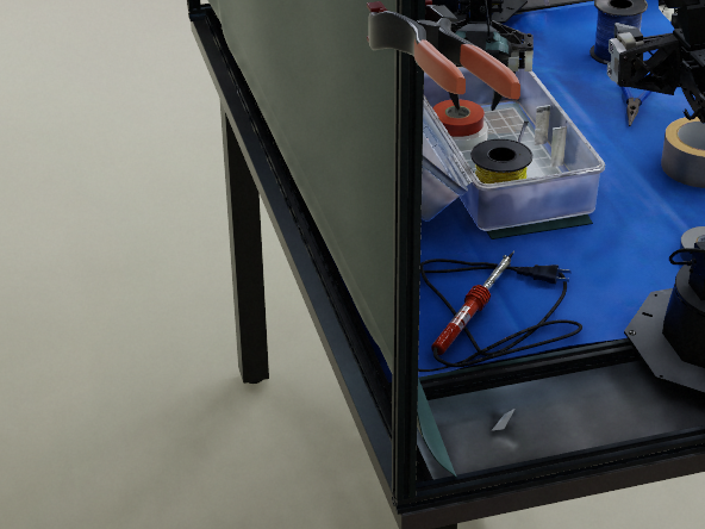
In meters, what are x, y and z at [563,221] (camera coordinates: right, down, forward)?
(0.275, -0.057, 1.939)

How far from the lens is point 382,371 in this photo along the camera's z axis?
1667 mm

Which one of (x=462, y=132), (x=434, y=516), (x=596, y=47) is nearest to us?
(x=434, y=516)

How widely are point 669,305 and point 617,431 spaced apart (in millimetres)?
158

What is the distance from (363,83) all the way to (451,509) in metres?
0.445

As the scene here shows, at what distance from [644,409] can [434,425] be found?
24.3 cm

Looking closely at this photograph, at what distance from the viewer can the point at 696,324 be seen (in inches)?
63.62

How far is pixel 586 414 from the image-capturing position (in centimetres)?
163.6

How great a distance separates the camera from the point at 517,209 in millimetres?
1904

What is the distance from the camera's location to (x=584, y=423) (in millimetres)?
1623

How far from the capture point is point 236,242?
2621mm

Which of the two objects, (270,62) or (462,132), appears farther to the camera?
(462,132)

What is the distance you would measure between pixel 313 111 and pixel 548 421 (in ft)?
1.417

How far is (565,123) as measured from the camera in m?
2.013

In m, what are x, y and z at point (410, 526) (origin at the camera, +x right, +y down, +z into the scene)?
(0.059, 0.267, 1.523)

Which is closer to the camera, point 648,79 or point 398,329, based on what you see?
point 398,329

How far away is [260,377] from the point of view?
280.8 cm
